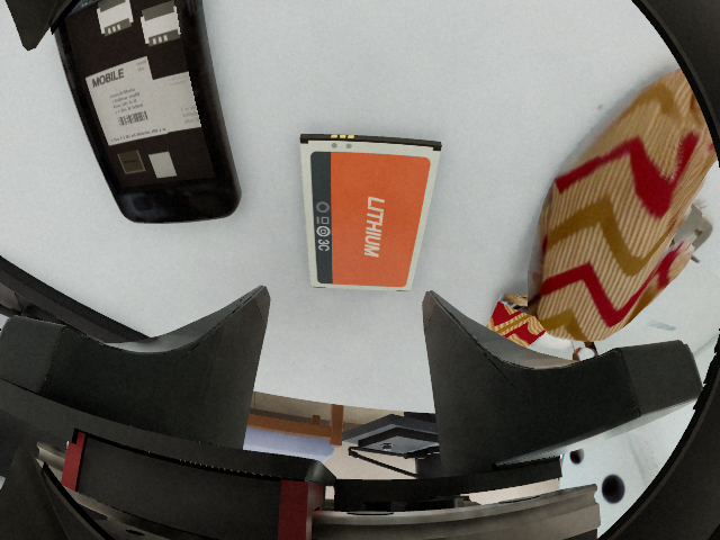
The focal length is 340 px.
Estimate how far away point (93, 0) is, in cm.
6.7
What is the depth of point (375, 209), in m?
0.15
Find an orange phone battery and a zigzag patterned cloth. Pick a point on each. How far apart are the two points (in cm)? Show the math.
Orange phone battery: at (379, 248), depth ~ 16.3 cm
Zigzag patterned cloth: at (628, 190), depth ~ 9.8 cm
Gap in the image plane ~ 9.3 cm
Depth gap = 16.3 - 9.8 = 6.5 cm
Straight-line distance = sqrt(gap in the image plane**2 + depth gap**2) = sqrt(9.3**2 + 6.5**2) = 11.3 cm
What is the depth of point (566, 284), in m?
0.14
